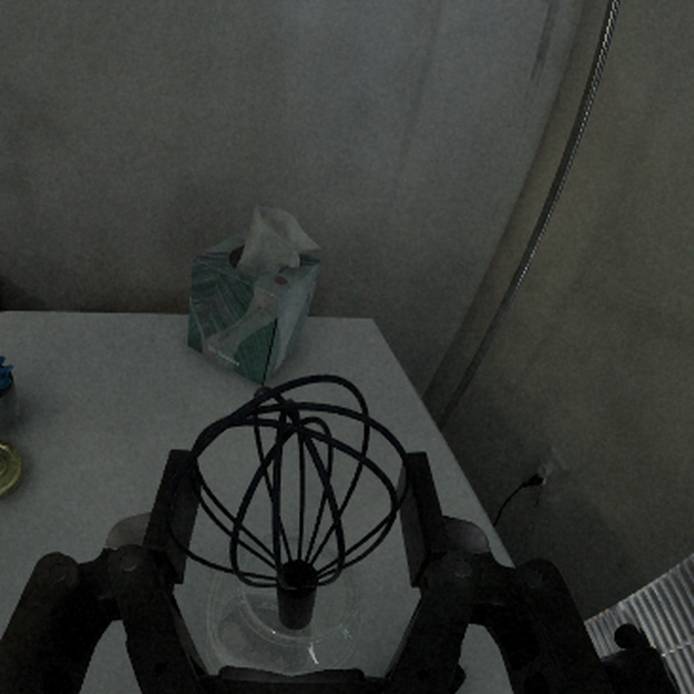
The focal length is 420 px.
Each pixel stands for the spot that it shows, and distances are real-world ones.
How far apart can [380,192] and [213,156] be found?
0.316 meters

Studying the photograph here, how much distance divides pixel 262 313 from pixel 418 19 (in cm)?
56.6

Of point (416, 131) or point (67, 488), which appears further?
point (416, 131)

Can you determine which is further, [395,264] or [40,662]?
[395,264]

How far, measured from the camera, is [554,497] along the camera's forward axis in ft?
2.539

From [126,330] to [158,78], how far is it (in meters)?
0.386

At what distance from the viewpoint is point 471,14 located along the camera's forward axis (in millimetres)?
562

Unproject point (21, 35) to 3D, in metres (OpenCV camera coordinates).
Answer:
(-0.472, -0.458, 0.361)

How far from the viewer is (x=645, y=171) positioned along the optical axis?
565mm

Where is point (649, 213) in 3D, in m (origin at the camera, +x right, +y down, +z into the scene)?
(0.528, -0.217, 0.573)

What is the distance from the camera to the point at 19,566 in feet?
0.800

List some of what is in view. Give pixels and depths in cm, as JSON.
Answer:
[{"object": "tissue", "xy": [272, 247], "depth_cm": 44.8}, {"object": "black whisk", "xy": [294, 594], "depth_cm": 18.0}, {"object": "blue succulent", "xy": [0, 401], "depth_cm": 30.3}, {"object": "long thin metal pole", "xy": [594, 71], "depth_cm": 35.4}]

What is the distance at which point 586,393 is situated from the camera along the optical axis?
28.32 inches

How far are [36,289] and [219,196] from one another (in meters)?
0.402

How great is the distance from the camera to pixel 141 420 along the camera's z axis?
40.8 centimetres

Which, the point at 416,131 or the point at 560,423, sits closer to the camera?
the point at 416,131

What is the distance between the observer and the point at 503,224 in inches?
35.62

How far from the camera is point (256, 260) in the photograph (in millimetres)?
471
